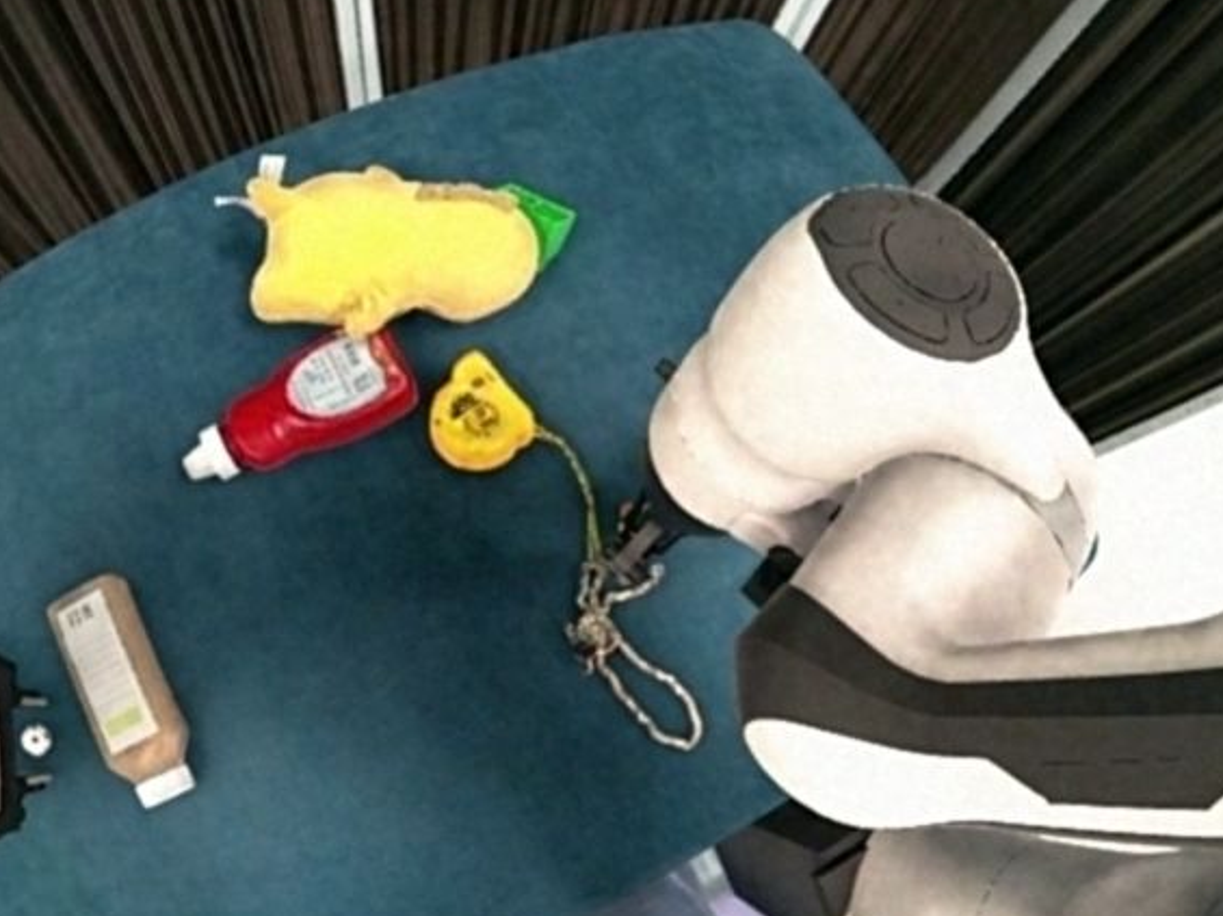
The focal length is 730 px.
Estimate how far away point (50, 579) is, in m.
0.502
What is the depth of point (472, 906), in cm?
48.4
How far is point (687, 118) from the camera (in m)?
0.616
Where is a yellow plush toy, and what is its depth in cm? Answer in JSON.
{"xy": [449, 260], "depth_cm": 46.4}
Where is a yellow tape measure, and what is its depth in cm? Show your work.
Position in the image: (470, 434)
Endpoints: (437, 450), (510, 387)
Apparent size = √((510 − 437)² + (450 − 387)²) = 96 px
Real size ≈ 6.9 cm
Distance from the camera = focal length × real size / apparent size = 730 × 6.9 / 96 = 52.5 cm
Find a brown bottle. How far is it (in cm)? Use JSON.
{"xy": [111, 698], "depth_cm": 45.2}
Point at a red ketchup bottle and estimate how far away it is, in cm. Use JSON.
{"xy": [343, 390], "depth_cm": 49.1}
